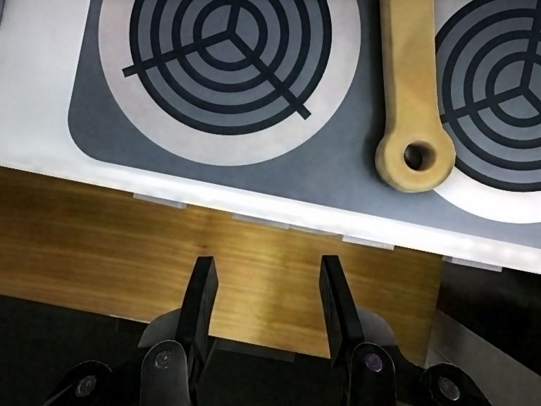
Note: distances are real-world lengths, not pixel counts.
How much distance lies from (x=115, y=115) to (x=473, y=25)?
164mm

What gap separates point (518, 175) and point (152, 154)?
6.41 inches

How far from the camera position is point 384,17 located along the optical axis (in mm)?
109

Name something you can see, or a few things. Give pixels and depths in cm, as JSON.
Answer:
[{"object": "wooden utensil", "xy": [415, 49], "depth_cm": 10.4}]

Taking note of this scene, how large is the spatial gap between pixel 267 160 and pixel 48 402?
102 millimetres

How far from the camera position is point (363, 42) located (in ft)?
0.375

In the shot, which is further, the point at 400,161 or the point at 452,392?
the point at 400,161

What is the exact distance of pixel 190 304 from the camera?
92mm

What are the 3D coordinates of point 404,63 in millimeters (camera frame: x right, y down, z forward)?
(54, -57, 104)

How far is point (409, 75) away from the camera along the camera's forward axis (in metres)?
0.104

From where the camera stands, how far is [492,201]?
11.4cm

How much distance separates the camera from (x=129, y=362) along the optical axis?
0.080m

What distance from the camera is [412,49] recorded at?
4.10 inches

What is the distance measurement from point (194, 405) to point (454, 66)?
0.552 feet

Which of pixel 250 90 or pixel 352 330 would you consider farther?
pixel 250 90

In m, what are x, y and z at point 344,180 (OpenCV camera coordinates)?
(0.033, -0.010, 0.115)

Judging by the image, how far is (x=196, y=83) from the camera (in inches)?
4.53

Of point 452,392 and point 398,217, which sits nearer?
point 452,392
